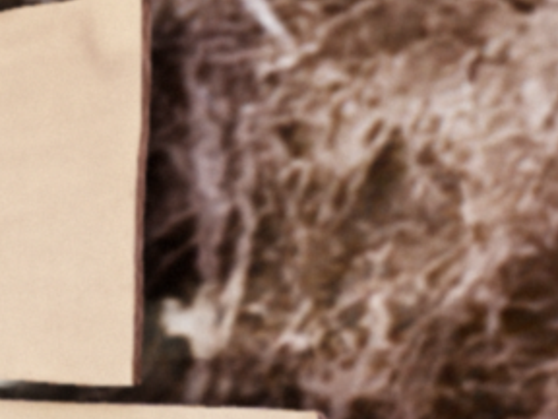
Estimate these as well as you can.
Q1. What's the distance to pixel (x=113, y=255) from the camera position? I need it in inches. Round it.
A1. 4 in

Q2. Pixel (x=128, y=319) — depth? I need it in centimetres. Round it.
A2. 11 cm

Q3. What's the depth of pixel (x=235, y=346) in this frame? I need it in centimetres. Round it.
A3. 13 cm

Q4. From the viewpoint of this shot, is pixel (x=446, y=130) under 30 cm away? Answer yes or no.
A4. Yes

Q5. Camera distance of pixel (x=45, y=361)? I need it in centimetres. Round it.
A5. 12 cm

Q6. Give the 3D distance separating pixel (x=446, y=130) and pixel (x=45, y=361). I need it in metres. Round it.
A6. 0.06 m

